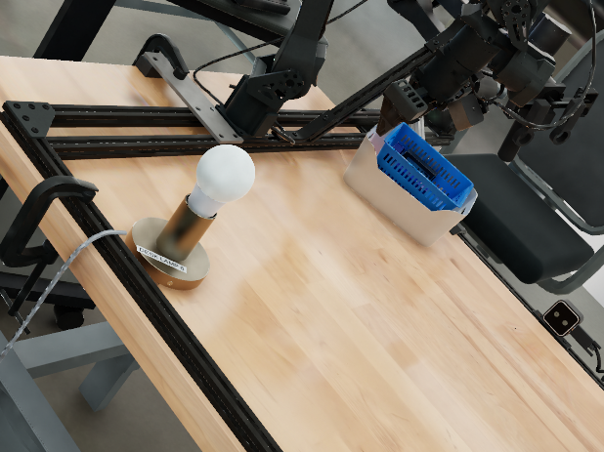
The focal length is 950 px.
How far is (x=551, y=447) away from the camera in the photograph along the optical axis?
48.09 inches

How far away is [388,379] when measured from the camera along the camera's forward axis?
1119 mm

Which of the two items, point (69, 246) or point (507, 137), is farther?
point (507, 137)

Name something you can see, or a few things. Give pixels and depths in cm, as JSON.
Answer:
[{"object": "blue container", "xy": [403, 129], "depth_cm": 150.7}, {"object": "lamp", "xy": [151, 242], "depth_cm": 101.6}, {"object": "plastic bin", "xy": [374, 192], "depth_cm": 143.3}]

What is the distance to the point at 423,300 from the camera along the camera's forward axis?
4.327 feet

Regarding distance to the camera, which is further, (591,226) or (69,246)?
(591,226)

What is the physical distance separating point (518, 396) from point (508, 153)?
0.602 metres

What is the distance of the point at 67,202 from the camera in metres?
1.001

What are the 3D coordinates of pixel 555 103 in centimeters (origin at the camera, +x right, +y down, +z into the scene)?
(43.8, -21.1, 164.2)

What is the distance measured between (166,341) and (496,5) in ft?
2.008

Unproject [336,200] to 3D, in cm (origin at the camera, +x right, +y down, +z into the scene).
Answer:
(5.1, -3.7, 139.3)

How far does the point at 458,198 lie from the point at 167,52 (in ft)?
1.621

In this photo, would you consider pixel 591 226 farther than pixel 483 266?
Yes

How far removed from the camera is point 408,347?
120.0 cm

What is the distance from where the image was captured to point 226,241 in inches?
44.77

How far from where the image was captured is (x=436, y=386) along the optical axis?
1.170 metres

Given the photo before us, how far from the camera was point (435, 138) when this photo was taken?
1.785 m

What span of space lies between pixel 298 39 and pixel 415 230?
357mm
